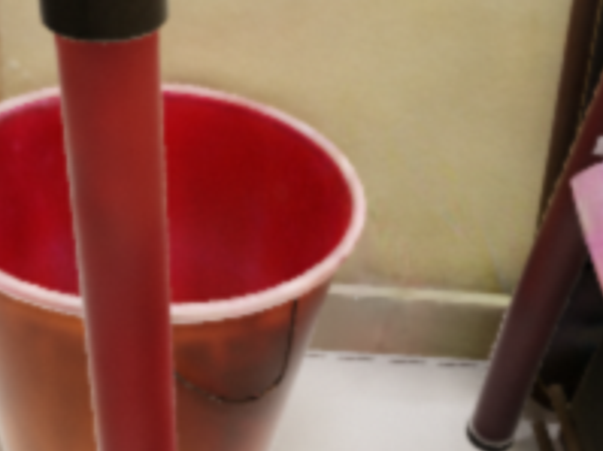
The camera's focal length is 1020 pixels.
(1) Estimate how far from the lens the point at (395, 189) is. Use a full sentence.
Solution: The estimated depth of the point at (395, 189) from the camera is 95.7 cm.
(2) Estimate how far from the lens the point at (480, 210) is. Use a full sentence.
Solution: The distance between the lens and the point at (480, 210) is 97.9 cm.
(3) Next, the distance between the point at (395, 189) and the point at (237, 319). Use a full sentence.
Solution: The point at (237, 319) lies at a distance from the point at (395, 189) of about 32.9 cm.
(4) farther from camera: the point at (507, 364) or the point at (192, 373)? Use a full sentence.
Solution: Comparing how far the point at (507, 364) and the point at (192, 373) are from the camera, the farther is the point at (507, 364).
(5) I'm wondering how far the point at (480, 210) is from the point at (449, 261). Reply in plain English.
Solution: Straight-line distance, the point at (449, 261) to the point at (480, 210): 6.8 cm.
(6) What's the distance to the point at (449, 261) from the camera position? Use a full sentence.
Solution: The distance from the camera to the point at (449, 261) is 101.8 cm.
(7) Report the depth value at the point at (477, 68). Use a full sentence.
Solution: The point at (477, 68) appears at a camera distance of 88.1 cm.
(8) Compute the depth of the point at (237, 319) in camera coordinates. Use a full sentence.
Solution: The image puts the point at (237, 319) at a depth of 67.0 cm.
